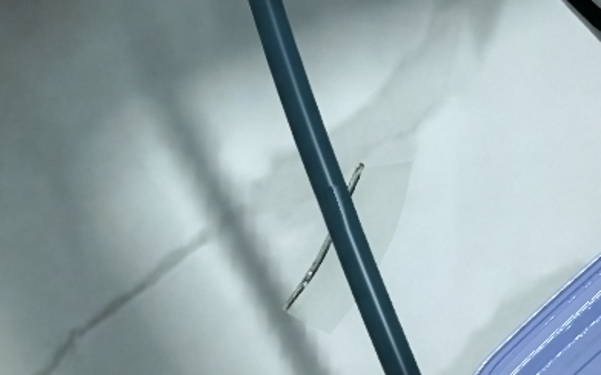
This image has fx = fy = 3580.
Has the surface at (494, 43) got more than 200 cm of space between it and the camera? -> Nope.
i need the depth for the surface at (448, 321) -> Somewhere near 98.3 cm.
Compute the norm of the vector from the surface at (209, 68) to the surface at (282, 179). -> Approximately 4.4 cm.
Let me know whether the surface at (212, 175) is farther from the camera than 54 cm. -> Yep.
